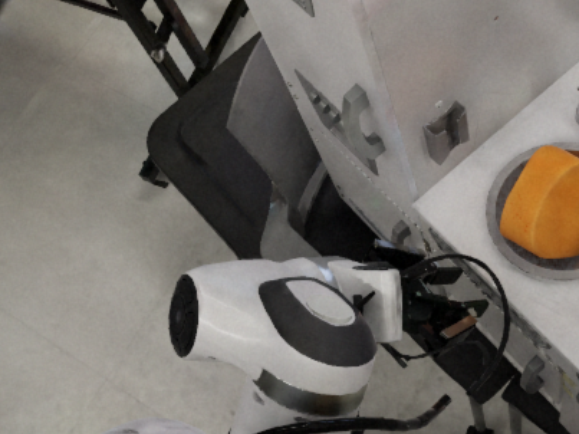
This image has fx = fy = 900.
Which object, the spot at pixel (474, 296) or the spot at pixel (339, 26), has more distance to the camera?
the spot at pixel (474, 296)
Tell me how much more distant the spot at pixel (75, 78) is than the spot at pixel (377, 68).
155.4 cm
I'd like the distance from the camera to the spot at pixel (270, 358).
68.6 cm
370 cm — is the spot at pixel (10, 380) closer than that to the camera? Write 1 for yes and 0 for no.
1
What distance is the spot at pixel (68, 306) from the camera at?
208.7 cm
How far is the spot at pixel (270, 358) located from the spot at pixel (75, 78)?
180.3 cm
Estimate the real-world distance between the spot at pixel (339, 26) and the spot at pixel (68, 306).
147.8 cm
